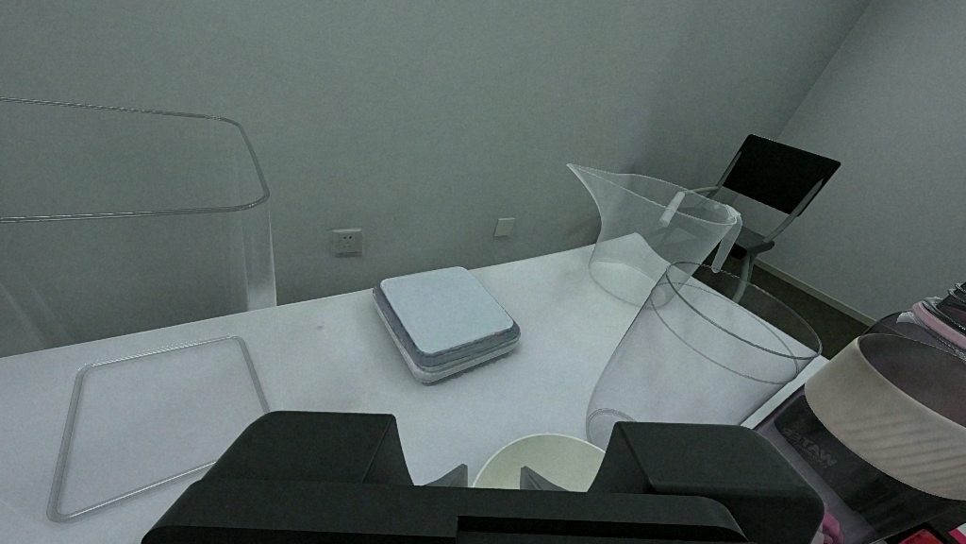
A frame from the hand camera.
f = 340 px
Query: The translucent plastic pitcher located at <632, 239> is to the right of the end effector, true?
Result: Yes
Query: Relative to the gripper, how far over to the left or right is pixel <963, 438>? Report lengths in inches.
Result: 9.0 in to the right
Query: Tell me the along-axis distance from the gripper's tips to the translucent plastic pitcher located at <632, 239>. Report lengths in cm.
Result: About 31.9 cm
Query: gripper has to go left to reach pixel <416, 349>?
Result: Yes
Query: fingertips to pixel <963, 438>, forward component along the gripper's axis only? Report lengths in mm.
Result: About 31 mm
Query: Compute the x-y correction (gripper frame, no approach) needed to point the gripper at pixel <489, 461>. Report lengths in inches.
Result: 0.1 in to the left; 1.6 in down
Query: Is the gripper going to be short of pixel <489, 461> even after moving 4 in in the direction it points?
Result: No
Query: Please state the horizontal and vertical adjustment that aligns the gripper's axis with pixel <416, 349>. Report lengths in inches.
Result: 2.6 in to the left; 1.2 in down
